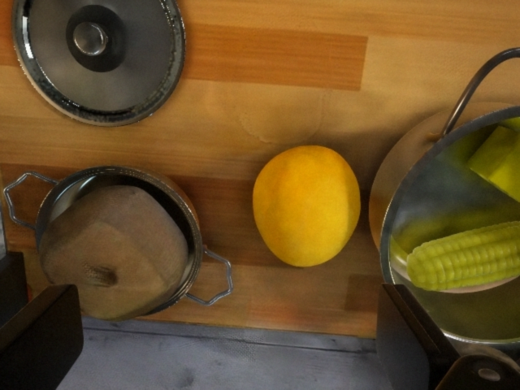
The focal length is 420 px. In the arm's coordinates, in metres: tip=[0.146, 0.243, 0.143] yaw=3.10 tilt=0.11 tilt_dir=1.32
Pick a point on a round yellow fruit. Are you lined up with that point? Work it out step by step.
Round yellow fruit: pixel (297, 193)
Where the gripper would land: (250, 169)
Gap right in the image ≈ 0.026 m
Gap up in the image ≈ 0.004 m
Image right, in the arm's axes = (cos(yaw), sin(yaw)) = (cos(3.10), sin(3.10)) = (-0.999, 0.042)
Image up, in the arm's axes = (-sin(yaw), cos(yaw)) = (-0.042, -0.999)
Move = gap right × image right + gap up × image up = 0.026 × (-0.999, 0.042) + 0.004 × (-0.042, -0.999) = (-0.026, -0.003) m
Goal = tip + move = (0.146, 0.243) + (-0.026, -0.003) = (0.120, 0.240) m
Length of the move = √((-0.026)² + (-0.003)²) = 0.026 m
Lined up (within 0.02 m)? 0.026 ≥ 0.02, so no
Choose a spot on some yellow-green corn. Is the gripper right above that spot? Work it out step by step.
Yellow-green corn: pixel (460, 259)
Where the gripper would land: (250, 169)
Gap right in the image ≈ 0.123 m
Gap up in the image ≈ -0.045 m
Image right, in the arm's axes = (cos(yaw), sin(yaw)) = (cos(3.10), sin(3.10)) = (-0.999, 0.042)
Image up, in the arm's axes = (-sin(yaw), cos(yaw)) = (-0.042, -0.999)
Move = gap right × image right + gap up × image up = 0.123 × (-0.999, 0.042) + (-0.045) × (-0.042, -0.999) = (-0.121, 0.050) m
Goal = tip + move = (0.146, 0.243) + (-0.121, 0.050) = (0.025, 0.293) m
Length of the move = √((-0.121)² + 0.050²) = 0.131 m
Lined up (within 0.02 m)? 0.131 ≥ 0.02, so no
